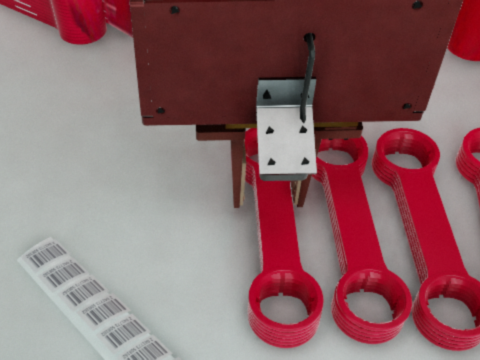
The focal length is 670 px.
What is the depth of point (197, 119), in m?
0.34
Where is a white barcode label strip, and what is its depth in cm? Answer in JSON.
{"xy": [67, 280], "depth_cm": 39.1}
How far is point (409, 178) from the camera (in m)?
0.41
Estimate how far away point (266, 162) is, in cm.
31.9
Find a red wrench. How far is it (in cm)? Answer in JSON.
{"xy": [282, 219], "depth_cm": 39.1}
